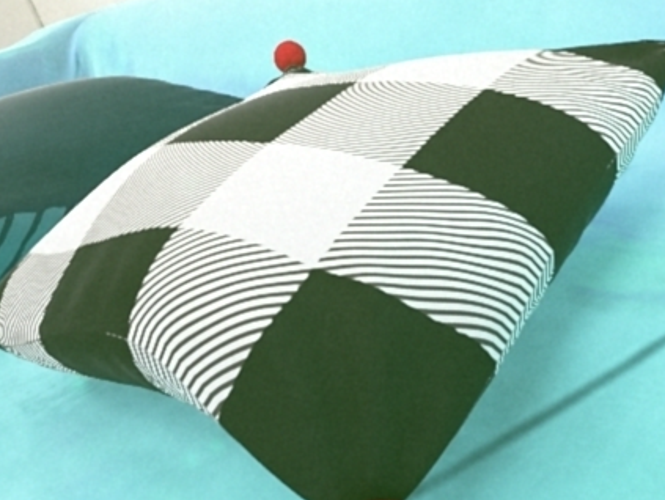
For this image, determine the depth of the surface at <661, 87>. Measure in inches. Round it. Approximately 13 in.
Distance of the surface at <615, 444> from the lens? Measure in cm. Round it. Somewhere near 27 cm.
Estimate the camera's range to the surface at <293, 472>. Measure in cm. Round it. Around 21 cm.
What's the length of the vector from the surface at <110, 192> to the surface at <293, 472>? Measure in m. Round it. They're about 0.21 m apart.
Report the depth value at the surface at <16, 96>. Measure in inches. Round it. That's 30 in.
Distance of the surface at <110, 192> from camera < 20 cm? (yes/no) no
